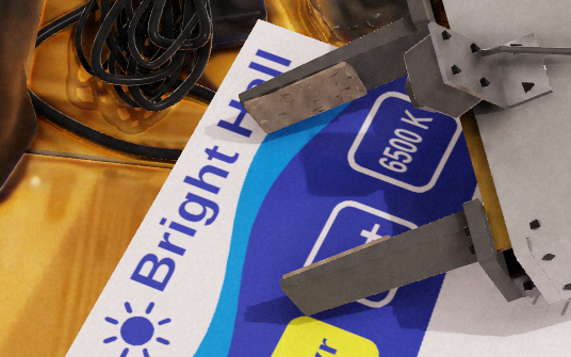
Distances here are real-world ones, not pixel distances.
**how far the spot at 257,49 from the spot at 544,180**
I get 181 mm.

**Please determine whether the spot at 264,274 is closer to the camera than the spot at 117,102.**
Yep

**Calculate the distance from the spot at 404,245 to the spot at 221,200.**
They're about 104 mm apart.

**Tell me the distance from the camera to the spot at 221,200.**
It's roughly 1016 mm from the lens.

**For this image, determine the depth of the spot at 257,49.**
Roughly 1056 mm.

